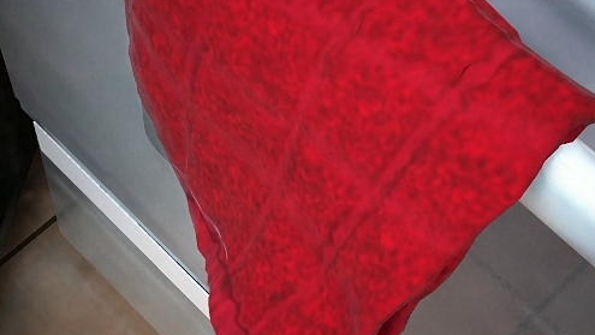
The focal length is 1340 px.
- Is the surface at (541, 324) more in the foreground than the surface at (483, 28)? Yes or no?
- No.
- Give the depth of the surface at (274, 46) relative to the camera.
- 13 inches.
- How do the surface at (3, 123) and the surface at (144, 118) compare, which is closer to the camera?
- The surface at (144, 118).
